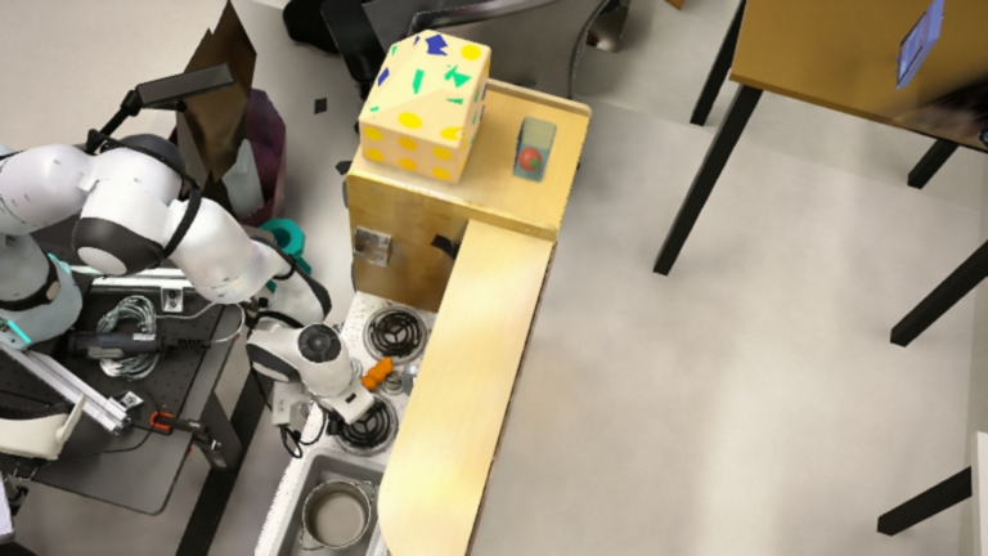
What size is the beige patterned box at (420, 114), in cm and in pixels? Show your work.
True size ≈ 24.4 cm
Endpoints: (405, 170), (444, 33)
Size in the image = √((444 − 405)² + (170 − 33)²) = 142 px
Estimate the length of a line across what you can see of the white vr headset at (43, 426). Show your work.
True size ≈ 8.8 cm
Endpoints: (43, 406), (43, 459)
Size in the image = 459 − 406 = 53 px
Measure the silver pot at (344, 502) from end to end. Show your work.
True size ≈ 13.4 cm
Endpoints: (335, 549), (339, 480)
Size in the image = √((339 − 335)² + (549 − 480)²) = 69 px
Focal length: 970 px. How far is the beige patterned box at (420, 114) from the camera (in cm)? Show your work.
Depth = focal length × true size / size in the image = 970 × 24.4 / 142 = 166.7 cm
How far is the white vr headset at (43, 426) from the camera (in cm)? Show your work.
Depth = focal length × true size / size in the image = 970 × 8.8 / 53 = 161.1 cm
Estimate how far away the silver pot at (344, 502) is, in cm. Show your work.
Depth = focal length × true size / size in the image = 970 × 13.4 / 69 = 188.4 cm
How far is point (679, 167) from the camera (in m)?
3.006
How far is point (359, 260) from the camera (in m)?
1.968
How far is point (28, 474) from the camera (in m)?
1.725
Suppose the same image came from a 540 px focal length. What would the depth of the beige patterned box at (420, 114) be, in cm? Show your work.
Depth = focal length × true size / size in the image = 540 × 24.4 / 142 = 92.8 cm
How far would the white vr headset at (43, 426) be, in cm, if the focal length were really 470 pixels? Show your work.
Depth = focal length × true size / size in the image = 470 × 8.8 / 53 = 78.0 cm
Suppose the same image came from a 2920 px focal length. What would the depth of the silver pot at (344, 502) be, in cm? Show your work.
Depth = focal length × true size / size in the image = 2920 × 13.4 / 69 = 567.1 cm
